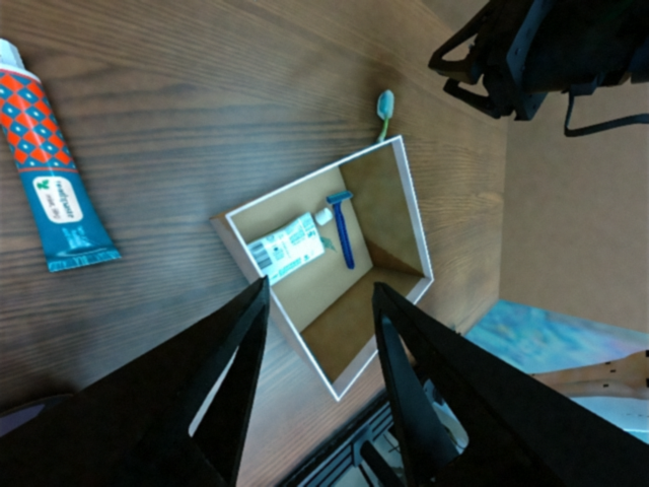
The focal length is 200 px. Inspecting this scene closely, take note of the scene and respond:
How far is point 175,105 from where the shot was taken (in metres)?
0.176

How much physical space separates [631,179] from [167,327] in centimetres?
104.8

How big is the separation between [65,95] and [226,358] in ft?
0.753

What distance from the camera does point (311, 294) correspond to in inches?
10.73

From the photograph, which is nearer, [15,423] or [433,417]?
[433,417]

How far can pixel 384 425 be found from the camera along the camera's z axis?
0.372 metres

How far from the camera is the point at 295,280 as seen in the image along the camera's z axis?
256 mm

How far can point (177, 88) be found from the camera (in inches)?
6.91

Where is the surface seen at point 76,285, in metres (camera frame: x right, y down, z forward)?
(-0.191, 0.032, 0.151)

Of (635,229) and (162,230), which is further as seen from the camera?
(635,229)

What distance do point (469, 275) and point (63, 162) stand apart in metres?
0.789

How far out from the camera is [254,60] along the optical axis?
0.686 feet

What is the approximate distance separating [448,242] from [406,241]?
321 millimetres

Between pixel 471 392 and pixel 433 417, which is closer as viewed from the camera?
pixel 471 392

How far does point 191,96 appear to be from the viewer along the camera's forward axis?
181mm

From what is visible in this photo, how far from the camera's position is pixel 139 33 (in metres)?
0.159

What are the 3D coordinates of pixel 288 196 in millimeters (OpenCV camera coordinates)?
(-44, -58, 241)

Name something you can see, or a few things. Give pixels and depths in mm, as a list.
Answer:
- blue razor (344, 195): 267 mm
